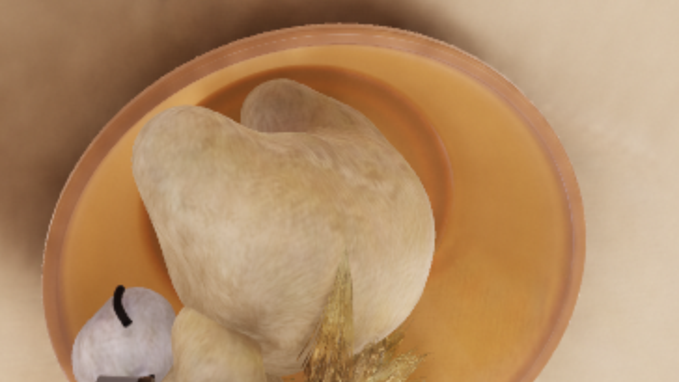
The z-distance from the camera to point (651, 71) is 0.202 m.
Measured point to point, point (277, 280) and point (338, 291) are 0.008 m apart.
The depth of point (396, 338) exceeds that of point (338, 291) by 0.051 m.
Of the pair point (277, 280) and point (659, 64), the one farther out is point (659, 64).
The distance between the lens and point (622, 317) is 0.226 m.
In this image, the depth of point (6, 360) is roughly 0.208 m.
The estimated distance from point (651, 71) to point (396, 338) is 0.060 m.
